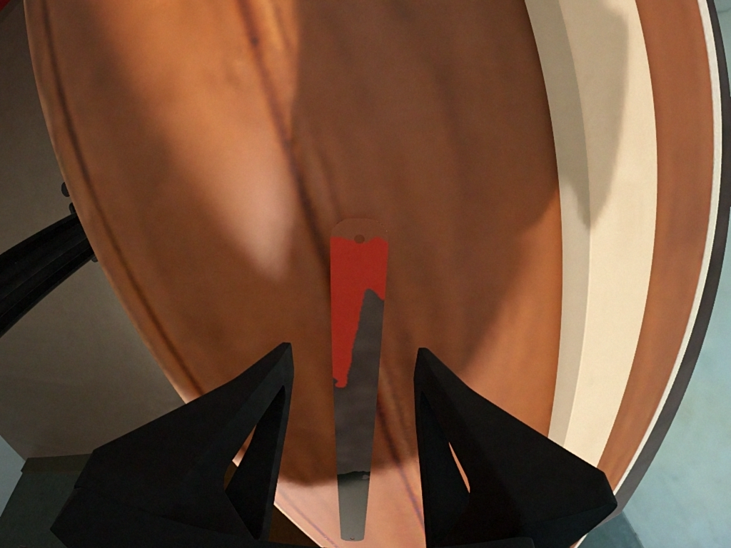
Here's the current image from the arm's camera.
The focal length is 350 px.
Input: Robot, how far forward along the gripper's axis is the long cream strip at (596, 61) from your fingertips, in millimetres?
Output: About 10 mm
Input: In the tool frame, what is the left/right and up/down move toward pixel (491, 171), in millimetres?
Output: Right by 49 mm, up by 58 mm
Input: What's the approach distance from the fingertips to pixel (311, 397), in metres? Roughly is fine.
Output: About 0.03 m
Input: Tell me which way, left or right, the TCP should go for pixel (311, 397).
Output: Left
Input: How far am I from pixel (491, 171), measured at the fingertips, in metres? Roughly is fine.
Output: About 0.08 m
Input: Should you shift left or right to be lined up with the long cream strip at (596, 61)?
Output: Right
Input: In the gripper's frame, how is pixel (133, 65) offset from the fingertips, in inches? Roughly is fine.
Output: Left by 3 in, up by 4 in, forward by 1 in
